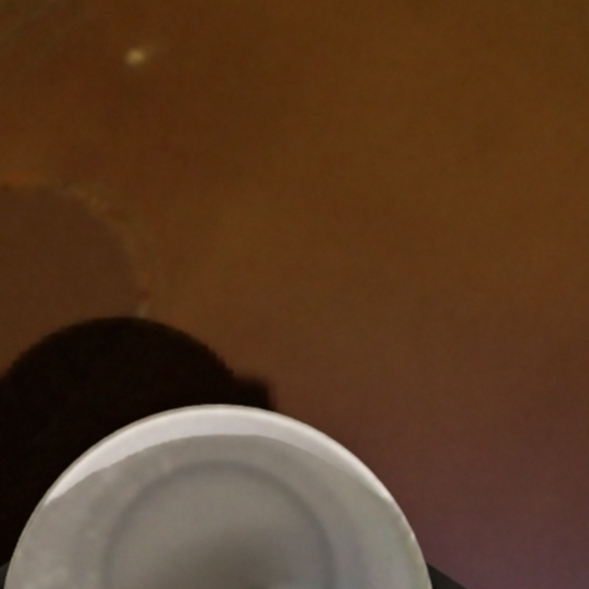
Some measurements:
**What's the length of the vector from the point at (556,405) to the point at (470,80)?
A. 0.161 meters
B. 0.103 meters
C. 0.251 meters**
B. 0.103 meters

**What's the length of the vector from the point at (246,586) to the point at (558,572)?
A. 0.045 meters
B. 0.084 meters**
B. 0.084 meters

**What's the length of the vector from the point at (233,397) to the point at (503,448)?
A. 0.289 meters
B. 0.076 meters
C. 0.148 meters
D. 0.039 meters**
B. 0.076 meters

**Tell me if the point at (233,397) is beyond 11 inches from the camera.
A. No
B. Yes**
A. No

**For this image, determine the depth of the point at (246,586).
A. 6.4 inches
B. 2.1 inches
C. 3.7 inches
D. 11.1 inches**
A. 6.4 inches

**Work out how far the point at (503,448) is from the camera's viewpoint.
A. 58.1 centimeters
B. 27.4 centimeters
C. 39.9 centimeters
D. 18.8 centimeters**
D. 18.8 centimeters

